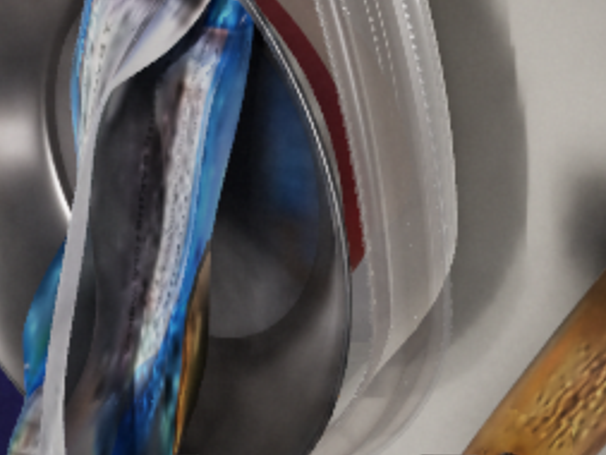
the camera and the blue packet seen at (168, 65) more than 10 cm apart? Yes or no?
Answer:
Yes.
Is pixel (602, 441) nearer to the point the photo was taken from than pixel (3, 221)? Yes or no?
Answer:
Yes.
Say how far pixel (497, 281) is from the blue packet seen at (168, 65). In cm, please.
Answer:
9.2
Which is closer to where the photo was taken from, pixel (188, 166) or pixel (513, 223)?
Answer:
pixel (188, 166)
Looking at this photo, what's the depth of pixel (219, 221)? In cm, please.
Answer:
21.0
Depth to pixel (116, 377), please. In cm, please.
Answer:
19.7
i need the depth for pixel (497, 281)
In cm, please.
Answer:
22.6
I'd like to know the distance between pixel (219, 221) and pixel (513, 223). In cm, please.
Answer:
6.5
